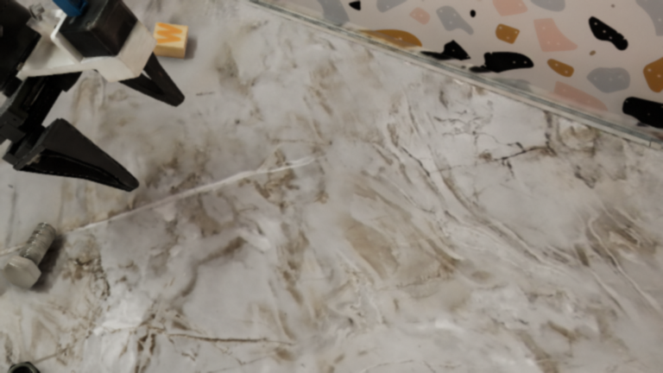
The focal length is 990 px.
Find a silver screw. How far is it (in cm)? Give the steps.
Location: (22, 264)
Opposite edges: (11, 283), (56, 231)
Apparent span = √((56 - 11)² + (283 - 231)²) = 69 px
Actual span ≈ 5.1 cm
Depth = focal length · actual span / apparent span = 990 · 5.1 / 69 = 73.2 cm
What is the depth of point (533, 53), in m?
0.956
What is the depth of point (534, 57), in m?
0.958
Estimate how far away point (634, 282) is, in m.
0.798
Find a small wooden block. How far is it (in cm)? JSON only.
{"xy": [174, 43], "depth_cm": 87.8}
